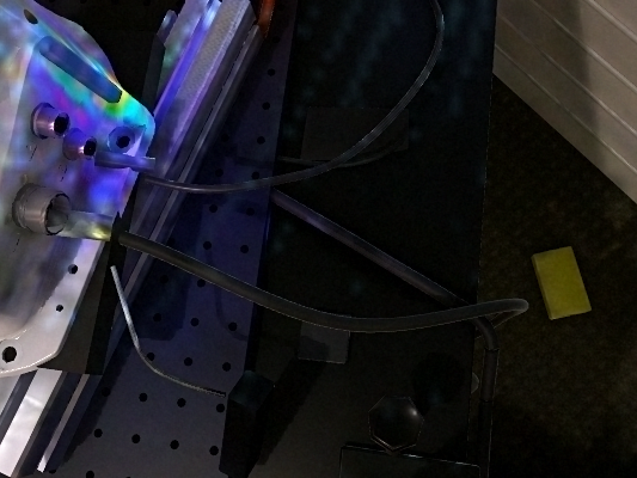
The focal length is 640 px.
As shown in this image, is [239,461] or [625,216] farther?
[625,216]

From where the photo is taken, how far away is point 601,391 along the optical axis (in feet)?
3.530

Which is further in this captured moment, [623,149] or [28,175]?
[623,149]

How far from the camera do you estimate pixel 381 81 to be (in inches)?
17.64

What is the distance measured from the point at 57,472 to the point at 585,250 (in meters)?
0.976

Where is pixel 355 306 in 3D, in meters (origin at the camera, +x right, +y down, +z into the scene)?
(0.024, 0.044, 0.414)

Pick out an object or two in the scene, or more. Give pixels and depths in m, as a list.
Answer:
- yellow sponge (562, 271): 1.105 m

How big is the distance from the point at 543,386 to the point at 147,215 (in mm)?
894

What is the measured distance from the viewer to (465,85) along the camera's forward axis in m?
0.440

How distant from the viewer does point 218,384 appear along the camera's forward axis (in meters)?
0.400

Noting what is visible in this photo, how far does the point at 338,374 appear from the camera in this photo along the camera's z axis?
1.328ft

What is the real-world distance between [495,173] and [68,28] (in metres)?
0.944

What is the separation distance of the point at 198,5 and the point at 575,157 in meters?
0.941

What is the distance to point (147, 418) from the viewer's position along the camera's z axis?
400 millimetres

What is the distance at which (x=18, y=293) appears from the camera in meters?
0.328

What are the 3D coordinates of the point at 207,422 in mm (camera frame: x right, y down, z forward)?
(-69, 114, 395)

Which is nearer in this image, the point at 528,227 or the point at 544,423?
the point at 544,423

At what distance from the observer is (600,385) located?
107.8 centimetres
